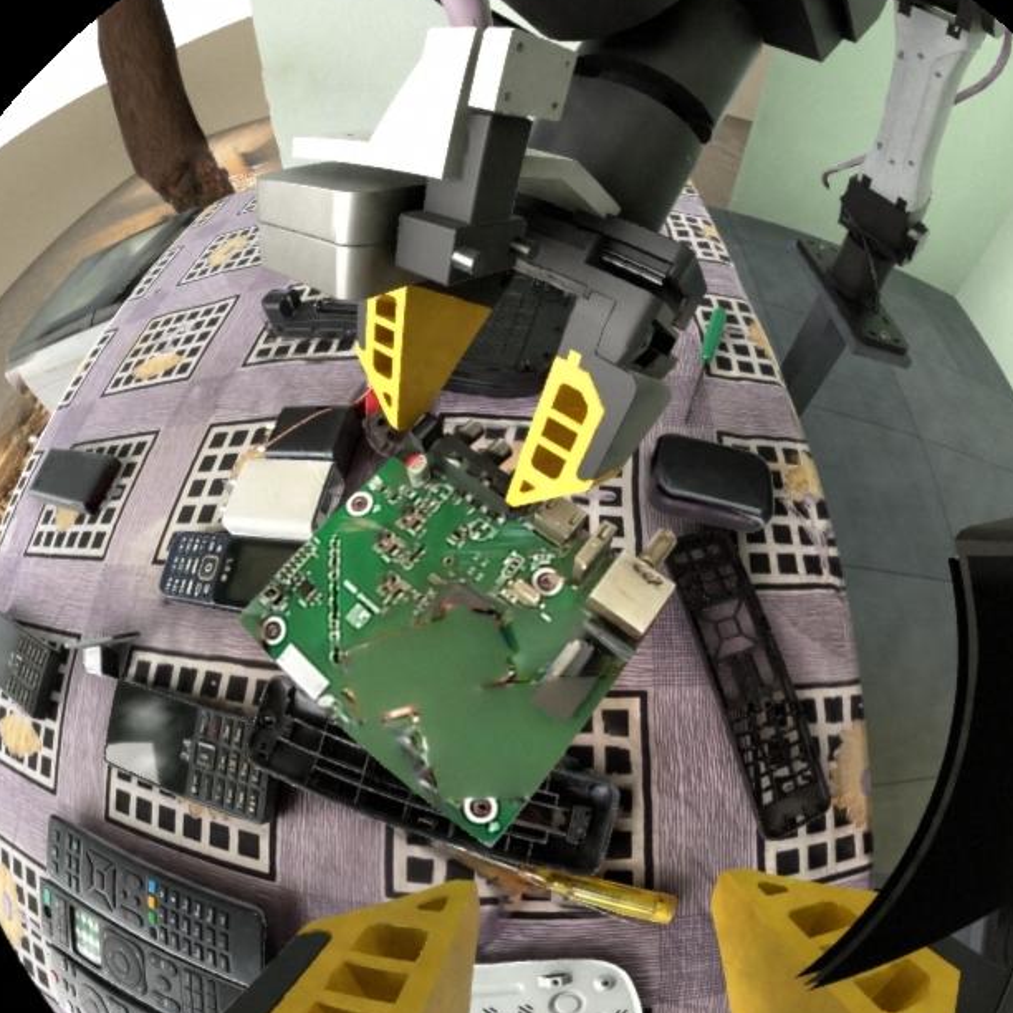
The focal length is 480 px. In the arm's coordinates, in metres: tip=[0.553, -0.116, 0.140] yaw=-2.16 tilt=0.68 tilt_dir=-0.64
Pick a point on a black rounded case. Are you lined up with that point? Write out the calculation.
Black rounded case: at (719, 484)
Going straight down, the gripper lands at: (556, 824)
Error right in the image ≈ 0.099 m
Error up in the image ≈ 0.187 m
Image right, in the arm's axes = (cos(yaw), sin(yaw)) = (cos(-2.16), sin(-2.16)) = (-0.556, -0.831)
Image up, in the arm's axes = (-sin(yaw), cos(yaw)) = (0.831, -0.556)
Move = error right * image right + error up * image up = 0.099 * (-0.556, -0.831) + 0.187 * (0.831, -0.556) = (0.100, -0.186) m
New position = tip + move = (0.553, -0.116) + (0.100, -0.186) = (0.653, -0.302) m
Distance to move = sqrt(0.100^2 + (-0.186)^2) = 0.211 m
Lined up (within 0.02 m)? 0.211 >= 0.02, so no
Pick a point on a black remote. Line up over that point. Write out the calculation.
Black remote: at (141, 906)
Going straight down, the gripper lands at: (556, 824)
Error right in the image ≈ -0.235 m
Error up in the image ≈ -0.085 m
Image right, in the arm's axes = (cos(yaw), sin(yaw)) = (cos(-2.16), sin(-2.16)) = (-0.556, -0.831)
Image up, in the arm's axes = (-sin(yaw), cos(yaw)) = (0.831, -0.556)
Move = error right * image right + error up * image up = -0.235 * (-0.556, -0.831) + (-0.085) * (0.831, -0.556) = (0.060, 0.243) m
New position = tip + move = (0.553, -0.116) + (0.060, 0.243) = (0.613, 0.127) m
Distance to move = sqrt(0.060^2 + 0.243^2) = 0.250 m
Lined up to begin with (within 0.02 m)? 0.250 >= 0.02, so no
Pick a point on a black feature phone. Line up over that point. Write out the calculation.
Black feature phone: at (174, 740)
Going straight down, the gripper lands at: (556, 824)
Error right in the image ≈ -0.216 m
Error up in the image ≈ 0.021 m
Image right, in the arm's axes = (cos(yaw), sin(yaw)) = (cos(-2.16), sin(-2.16)) = (-0.556, -0.831)
Image up, in the arm's axes = (-sin(yaw), cos(yaw)) = (0.831, -0.556)
Move = error right * image right + error up * image up = -0.216 * (-0.556, -0.831) + 0.021 * (0.831, -0.556) = (0.138, 0.168) m
New position = tip + move = (0.553, -0.116) + (0.138, 0.168) = (0.691, 0.052) m
Distance to move = sqrt(0.138^2 + 0.168^2) = 0.217 m
Lined up to begin with (within 0.02 m)? 0.217 >= 0.02, so no
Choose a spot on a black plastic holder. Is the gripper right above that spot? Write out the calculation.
Black plastic holder: at (280, 305)
Going straight down, the gripper lands at: (556, 824)
Error right in the image ≈ -0.231 m
Error up in the image ≈ 0.359 m
Image right, in the arm's axes = (cos(yaw), sin(yaw)) = (cos(-2.16), sin(-2.16)) = (-0.556, -0.831)
Image up, in the arm's axes = (-sin(yaw), cos(yaw)) = (0.831, -0.556)
Move = error right * image right + error up * image up = -0.231 * (-0.556, -0.831) + 0.359 * (0.831, -0.556) = (0.427, -0.008) m
New position = tip + move = (0.553, -0.116) + (0.427, -0.008) = (0.980, -0.124) m
Distance to move = sqrt(0.427^2 + (-0.008)^2) = 0.427 m
Lined up (within 0.02 m)? 0.427 >= 0.02, so no
